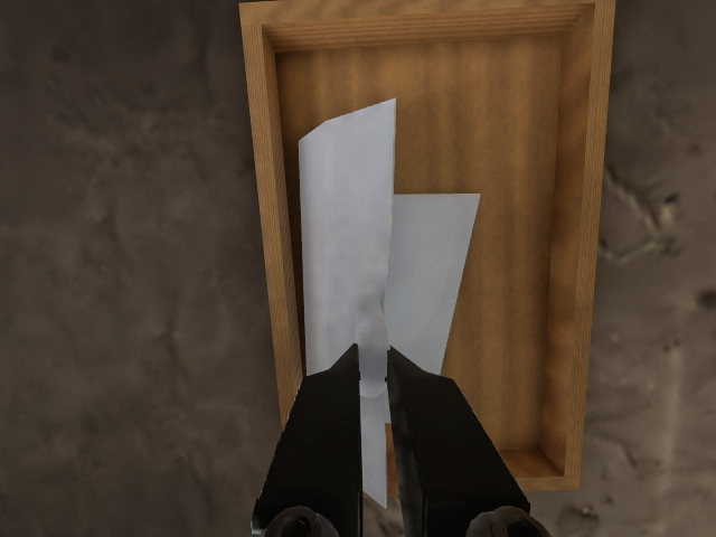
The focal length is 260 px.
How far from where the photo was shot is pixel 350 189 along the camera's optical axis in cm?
9.5

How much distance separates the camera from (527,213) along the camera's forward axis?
0.428 feet

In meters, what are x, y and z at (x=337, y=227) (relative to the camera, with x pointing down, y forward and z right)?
(-0.016, 0.101, -0.008)

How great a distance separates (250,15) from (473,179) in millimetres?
119

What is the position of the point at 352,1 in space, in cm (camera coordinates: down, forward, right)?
(-10.7, 10.3, -0.2)

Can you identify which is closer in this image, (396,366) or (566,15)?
(396,366)

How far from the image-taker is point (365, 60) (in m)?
0.122

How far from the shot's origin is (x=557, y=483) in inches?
5.21

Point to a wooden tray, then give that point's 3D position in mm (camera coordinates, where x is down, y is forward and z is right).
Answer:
(575, 59), at (-91, 113, 95)

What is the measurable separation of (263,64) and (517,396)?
205 mm

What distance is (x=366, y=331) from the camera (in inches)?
3.21

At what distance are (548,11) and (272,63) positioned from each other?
4.66 inches

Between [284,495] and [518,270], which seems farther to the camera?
[518,270]

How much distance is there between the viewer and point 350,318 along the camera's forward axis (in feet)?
0.310

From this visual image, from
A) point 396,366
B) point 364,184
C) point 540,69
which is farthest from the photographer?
point 540,69

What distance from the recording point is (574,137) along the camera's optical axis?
0.379 ft

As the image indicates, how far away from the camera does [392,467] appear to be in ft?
0.465

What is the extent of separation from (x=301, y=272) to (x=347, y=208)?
0.052 m
